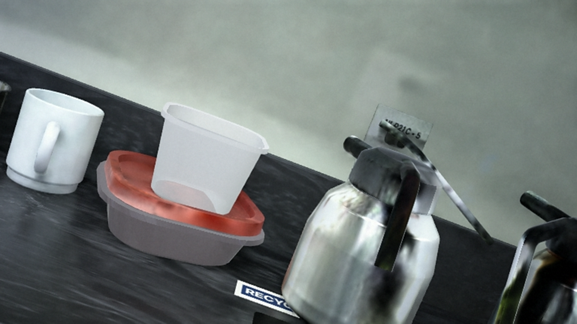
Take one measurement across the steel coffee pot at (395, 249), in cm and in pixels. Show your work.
True size ≈ 12.2 cm
Edges: (307, 219), (434, 270)
Apparent size = √((434 − 307)² + (270 − 219)²) = 137 px
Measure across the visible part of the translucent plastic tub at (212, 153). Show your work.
True size ≈ 8.7 cm
Edges: (159, 146), (247, 178)
Apparent size = √((247 − 159)² + (178 − 146)²) = 94 px
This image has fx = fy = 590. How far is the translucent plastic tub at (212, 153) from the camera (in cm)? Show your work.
Distance = focal length × true size / apparent size = 590 × 8.7 / 94 = 54.6 cm
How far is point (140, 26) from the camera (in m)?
0.671
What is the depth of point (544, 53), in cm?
67.2
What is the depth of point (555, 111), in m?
0.683
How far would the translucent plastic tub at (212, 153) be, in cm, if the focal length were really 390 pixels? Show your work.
Distance = focal length × true size / apparent size = 390 × 8.7 / 94 = 36.1 cm
